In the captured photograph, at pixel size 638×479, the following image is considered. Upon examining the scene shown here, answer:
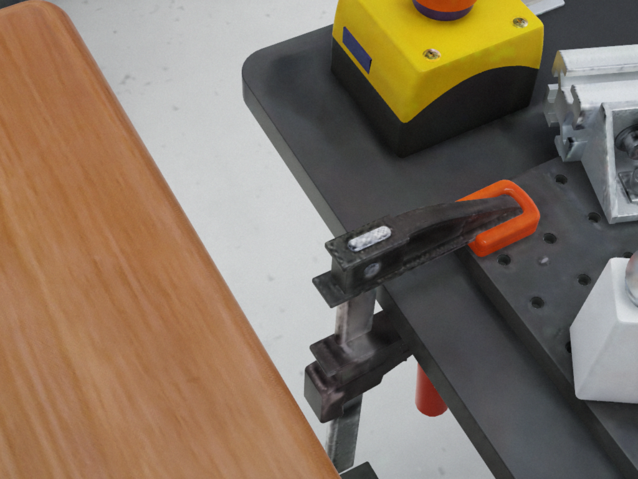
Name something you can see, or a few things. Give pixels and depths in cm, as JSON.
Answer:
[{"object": "clamp", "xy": [334, 398], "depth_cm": 50.9}]

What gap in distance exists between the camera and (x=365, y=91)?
52.0 cm

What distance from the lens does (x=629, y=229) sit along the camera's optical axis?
0.479 meters

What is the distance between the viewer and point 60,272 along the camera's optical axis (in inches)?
16.34

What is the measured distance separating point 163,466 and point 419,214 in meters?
0.150

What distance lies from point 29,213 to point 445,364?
7.29 inches

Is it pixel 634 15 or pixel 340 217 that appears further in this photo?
pixel 634 15

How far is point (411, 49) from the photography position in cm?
48.0

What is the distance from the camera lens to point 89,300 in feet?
1.339

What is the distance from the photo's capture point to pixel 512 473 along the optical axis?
0.421 meters

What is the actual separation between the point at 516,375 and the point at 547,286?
42 mm

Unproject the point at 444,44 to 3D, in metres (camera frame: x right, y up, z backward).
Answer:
(0.058, 0.089, -0.482)

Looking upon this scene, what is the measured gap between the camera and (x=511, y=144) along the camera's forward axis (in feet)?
1.718

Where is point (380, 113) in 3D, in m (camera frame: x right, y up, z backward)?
(0.030, 0.061, -0.514)

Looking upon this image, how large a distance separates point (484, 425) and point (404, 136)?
0.146 metres

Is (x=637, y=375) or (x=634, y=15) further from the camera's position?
(x=634, y=15)

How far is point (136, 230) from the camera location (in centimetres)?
42.8

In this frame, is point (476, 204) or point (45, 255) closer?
point (45, 255)
